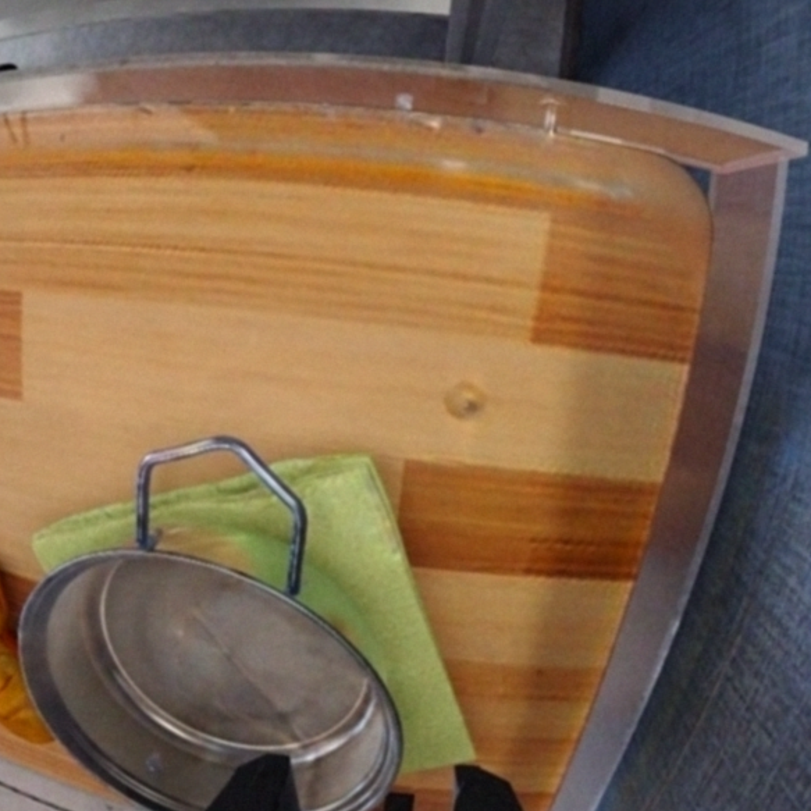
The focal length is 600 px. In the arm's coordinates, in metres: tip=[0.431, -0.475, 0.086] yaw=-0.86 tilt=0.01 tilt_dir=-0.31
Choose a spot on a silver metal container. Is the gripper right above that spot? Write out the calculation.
Silver metal container: pixel (153, 628)
Going straight down, the gripper lands at: (384, 684)
Error right in the image ≈ -0.067 m
Error up in the image ≈ 0.009 m
Image right, in the arm's axes = (cos(yaw), sin(yaw)) = (cos(-0.86), sin(-0.86)) = (0.652, -0.758)
Image up, in the arm's axes = (-sin(yaw), cos(yaw)) = (0.758, 0.652)
Move = error right × image right + error up × image up = -0.067 × (0.652, -0.758) + 0.009 × (0.758, 0.652) = (-0.037, 0.057) m
New position = tip + move = (0.431, -0.475) + (-0.037, 0.057) = (0.394, -0.418) m
Distance to move = √((-0.037)² + 0.057²) = 0.068 m
Lined up (within 0.02 m)? 0.068 ≥ 0.02, so no
